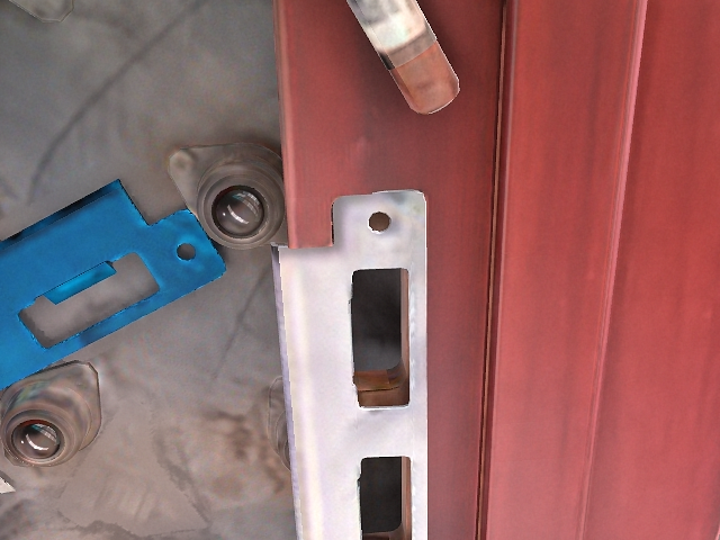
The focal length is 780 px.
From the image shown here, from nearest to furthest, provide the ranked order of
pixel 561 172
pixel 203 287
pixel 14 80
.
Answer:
pixel 561 172 < pixel 14 80 < pixel 203 287

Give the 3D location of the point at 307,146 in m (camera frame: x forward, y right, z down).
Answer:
(0.186, -0.012, -0.029)

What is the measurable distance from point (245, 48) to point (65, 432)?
128 mm

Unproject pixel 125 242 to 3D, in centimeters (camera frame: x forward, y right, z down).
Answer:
(22.9, -6.9, -0.8)

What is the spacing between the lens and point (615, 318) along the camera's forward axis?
213mm

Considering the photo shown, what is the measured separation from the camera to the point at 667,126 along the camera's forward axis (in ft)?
0.630

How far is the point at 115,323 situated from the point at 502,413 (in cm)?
11.9

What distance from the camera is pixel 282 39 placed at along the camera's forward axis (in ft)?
0.575

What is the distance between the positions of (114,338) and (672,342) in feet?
0.547

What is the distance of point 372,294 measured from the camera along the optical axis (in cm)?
24.7

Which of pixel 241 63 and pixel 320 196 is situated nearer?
pixel 320 196

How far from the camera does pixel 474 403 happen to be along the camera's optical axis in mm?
219

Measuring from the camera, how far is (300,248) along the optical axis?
0.196 metres

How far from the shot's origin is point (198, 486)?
271 millimetres

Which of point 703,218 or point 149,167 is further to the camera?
point 149,167

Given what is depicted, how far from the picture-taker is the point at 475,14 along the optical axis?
17.7cm

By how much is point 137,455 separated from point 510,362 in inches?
5.31
